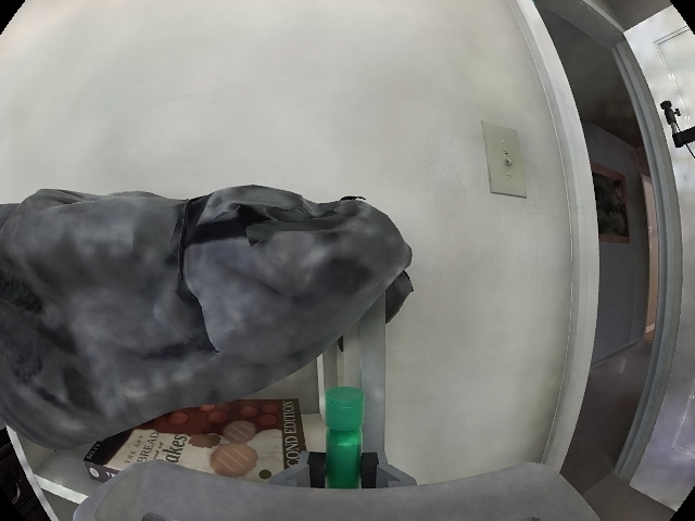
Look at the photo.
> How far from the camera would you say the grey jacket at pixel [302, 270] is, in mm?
106 mm.
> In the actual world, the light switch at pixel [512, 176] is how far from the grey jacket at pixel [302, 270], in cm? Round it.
42 cm.
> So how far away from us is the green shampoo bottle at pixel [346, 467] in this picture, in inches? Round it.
5 in.
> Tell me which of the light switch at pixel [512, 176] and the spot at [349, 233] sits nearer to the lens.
The spot at [349, 233].
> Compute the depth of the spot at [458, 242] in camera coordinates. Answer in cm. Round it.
38 cm.
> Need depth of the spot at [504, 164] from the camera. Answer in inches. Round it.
15 in.
